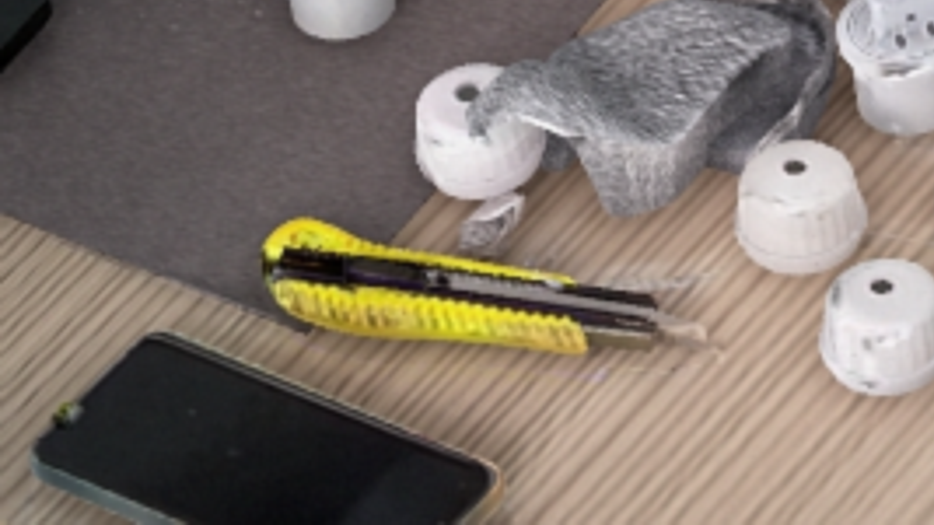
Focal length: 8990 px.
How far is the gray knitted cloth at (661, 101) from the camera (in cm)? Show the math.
Physical span ≈ 6.7 cm
Edge pixels: (625, 18), (694, 178)
Span in pixels = sqrt((694 - 625)^2 + (178 - 18)^2) = 174 px
Depth = focal length * physical span / span in pixels = 8990 * 6.7 / 174 = 346.2 cm
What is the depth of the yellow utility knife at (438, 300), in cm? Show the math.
Physical span ≈ 15.3 cm
Edge pixels: (258, 261), (653, 347)
Span in pixels = sqrt((653 - 258)^2 + (347 - 261)^2) = 404 px
Depth = focal length * physical span / span in pixels = 8990 * 15.3 / 404 = 340.5 cm
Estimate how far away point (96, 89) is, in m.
3.402
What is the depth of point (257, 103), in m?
3.391
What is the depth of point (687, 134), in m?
3.316
